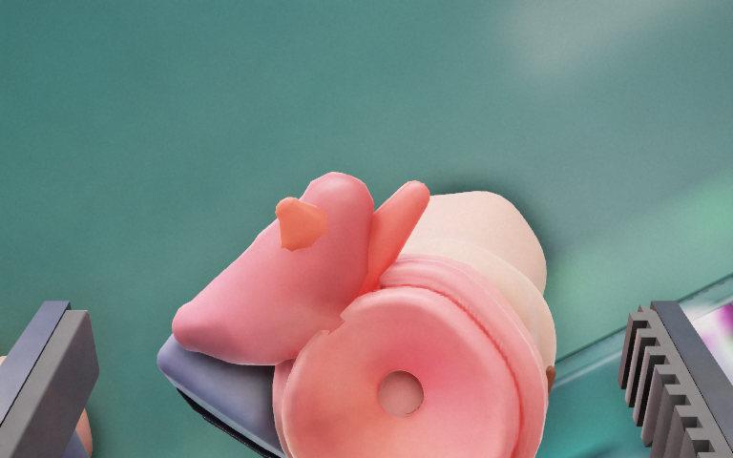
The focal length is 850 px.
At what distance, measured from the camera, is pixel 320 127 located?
18.3 centimetres

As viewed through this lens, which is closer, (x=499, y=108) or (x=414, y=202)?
(x=414, y=202)

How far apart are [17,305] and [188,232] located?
0.140 ft

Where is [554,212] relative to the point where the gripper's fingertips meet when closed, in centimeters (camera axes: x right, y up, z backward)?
(4.0, 2.0, -5.3)

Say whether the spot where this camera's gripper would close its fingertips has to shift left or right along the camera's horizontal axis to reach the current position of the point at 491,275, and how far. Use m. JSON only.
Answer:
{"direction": "right", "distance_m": 0.017}

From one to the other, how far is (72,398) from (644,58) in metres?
0.128

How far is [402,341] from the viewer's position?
0.349 feet

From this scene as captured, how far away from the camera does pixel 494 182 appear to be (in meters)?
0.178

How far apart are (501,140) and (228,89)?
2.35 inches

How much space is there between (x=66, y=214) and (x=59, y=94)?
0.087 ft

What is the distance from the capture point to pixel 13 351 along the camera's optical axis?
4.38 inches

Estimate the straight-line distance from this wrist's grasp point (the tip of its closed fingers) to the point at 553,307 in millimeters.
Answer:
66

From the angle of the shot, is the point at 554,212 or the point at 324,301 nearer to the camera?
the point at 324,301

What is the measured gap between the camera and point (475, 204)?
161 millimetres

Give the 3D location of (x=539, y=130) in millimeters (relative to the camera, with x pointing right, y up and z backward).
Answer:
(36, 20, -177)

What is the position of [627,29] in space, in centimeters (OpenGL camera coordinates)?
(5.4, 4.1, -17.5)

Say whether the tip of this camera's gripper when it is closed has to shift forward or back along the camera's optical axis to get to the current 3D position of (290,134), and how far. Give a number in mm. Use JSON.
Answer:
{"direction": "forward", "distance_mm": 60}

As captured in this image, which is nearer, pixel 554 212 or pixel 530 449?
pixel 530 449

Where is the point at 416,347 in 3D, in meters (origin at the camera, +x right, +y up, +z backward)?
(0.006, -0.015, -0.106)

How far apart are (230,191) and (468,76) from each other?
5.6 centimetres

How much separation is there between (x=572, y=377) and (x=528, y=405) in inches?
2.43

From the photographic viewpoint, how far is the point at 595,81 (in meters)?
0.176

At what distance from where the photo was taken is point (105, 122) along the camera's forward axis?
189 mm

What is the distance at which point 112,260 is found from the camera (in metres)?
0.188

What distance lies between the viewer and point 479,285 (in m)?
0.105
